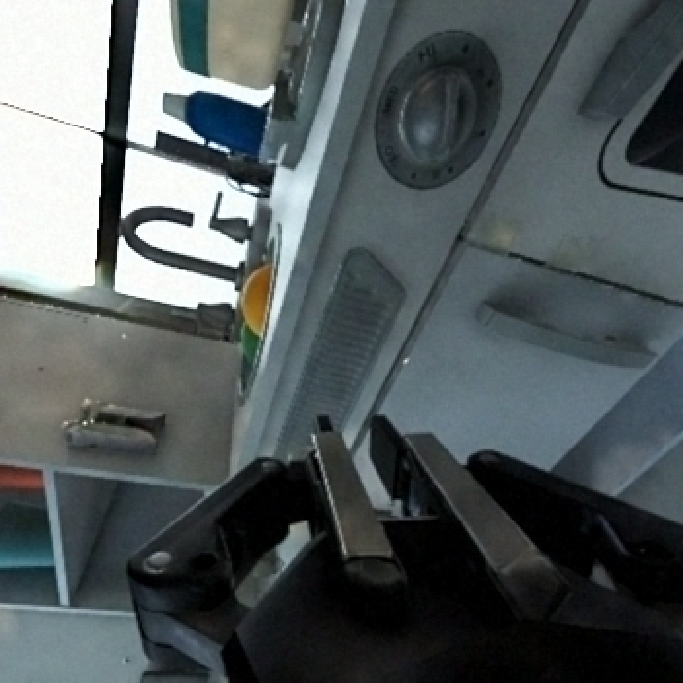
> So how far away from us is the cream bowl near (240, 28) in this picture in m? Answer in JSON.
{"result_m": 0.216}
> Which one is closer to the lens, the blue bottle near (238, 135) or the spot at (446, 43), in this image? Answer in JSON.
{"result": "spot at (446, 43)"}
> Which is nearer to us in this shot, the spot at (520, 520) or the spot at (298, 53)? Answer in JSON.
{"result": "spot at (520, 520)"}
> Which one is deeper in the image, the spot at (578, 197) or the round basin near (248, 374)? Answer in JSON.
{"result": "round basin near (248, 374)"}
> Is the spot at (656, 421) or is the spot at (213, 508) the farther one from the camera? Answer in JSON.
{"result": "spot at (656, 421)"}
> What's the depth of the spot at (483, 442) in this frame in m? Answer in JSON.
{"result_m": 0.317}
